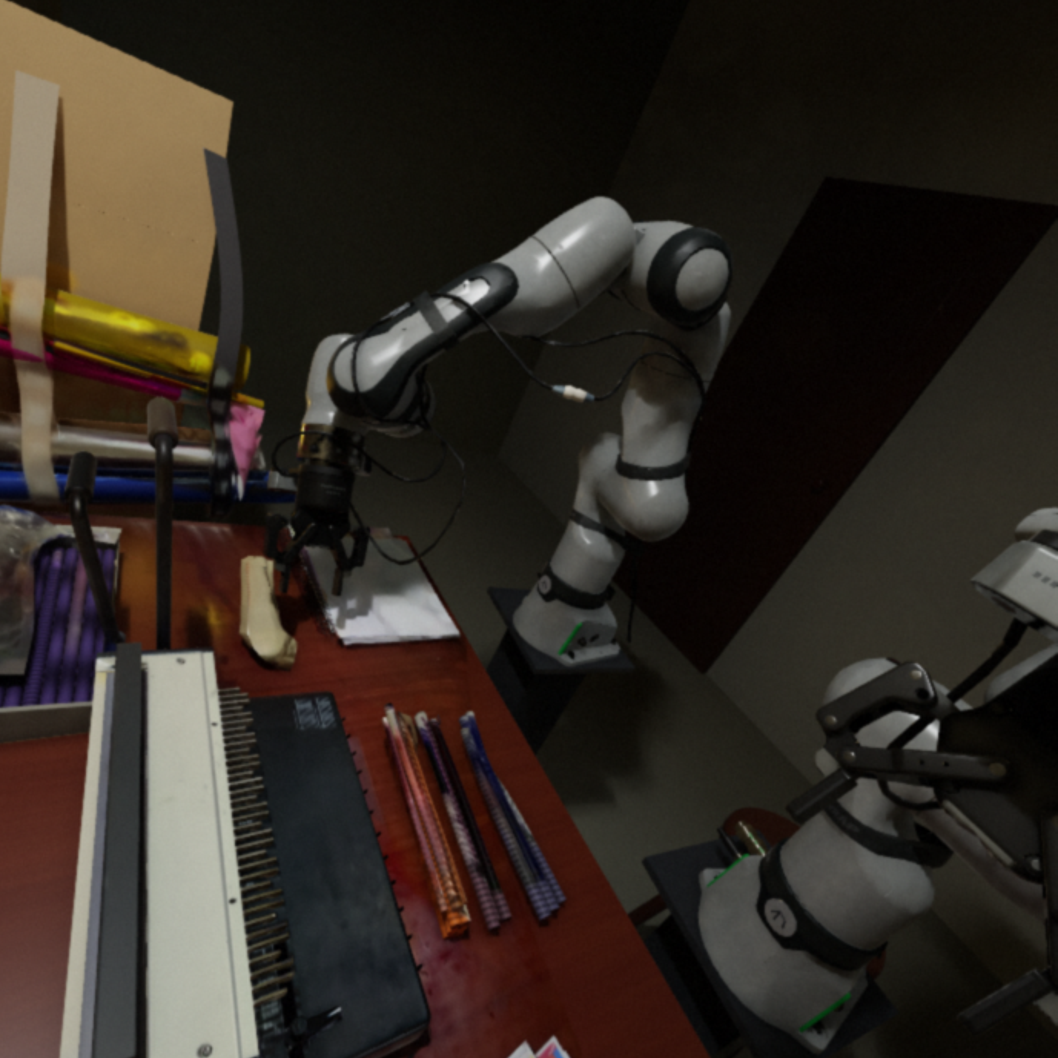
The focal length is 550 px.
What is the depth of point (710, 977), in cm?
62.1
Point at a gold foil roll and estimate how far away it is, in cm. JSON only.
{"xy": [183, 369], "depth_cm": 95.5}
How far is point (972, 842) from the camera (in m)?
0.46
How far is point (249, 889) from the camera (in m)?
0.44
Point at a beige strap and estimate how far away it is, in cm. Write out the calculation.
Pixel: (23, 274)
Endpoints: (28, 73), (34, 506)
Apparent size = √((34 - 28)² + (506 - 73)²) = 433 px
Physical size ≈ 61.1 cm
Depth = focal length · physical size / apparent size = 550 · 61.1 / 433 = 77.6 cm
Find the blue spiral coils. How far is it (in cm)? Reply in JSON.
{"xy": [502, 805], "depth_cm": 67.9}
